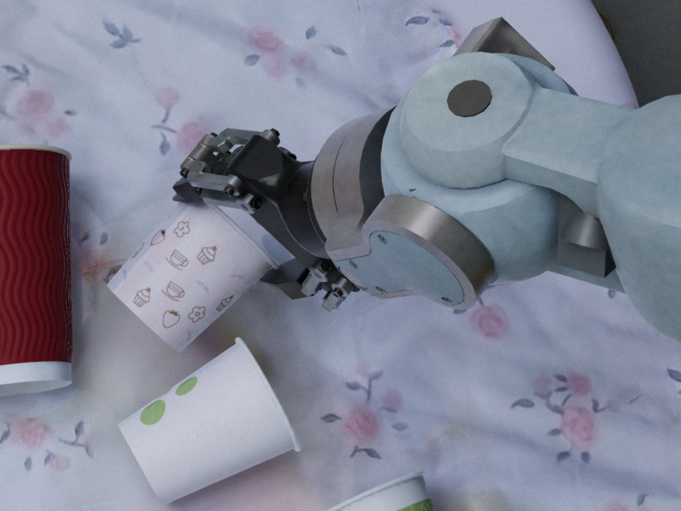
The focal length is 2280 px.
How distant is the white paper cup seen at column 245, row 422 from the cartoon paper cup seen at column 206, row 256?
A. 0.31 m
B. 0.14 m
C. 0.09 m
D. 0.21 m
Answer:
C.
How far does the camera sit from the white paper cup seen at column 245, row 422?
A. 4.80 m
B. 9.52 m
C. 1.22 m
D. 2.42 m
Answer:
C.
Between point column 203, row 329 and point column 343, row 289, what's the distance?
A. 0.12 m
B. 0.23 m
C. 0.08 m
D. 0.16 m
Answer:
A.
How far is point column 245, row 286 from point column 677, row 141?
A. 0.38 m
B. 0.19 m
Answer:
A.
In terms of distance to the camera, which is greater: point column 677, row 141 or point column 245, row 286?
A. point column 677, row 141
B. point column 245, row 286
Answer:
B.
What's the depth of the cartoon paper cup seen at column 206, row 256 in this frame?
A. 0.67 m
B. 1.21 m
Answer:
B.
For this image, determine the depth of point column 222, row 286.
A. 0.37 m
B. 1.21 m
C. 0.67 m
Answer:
B.
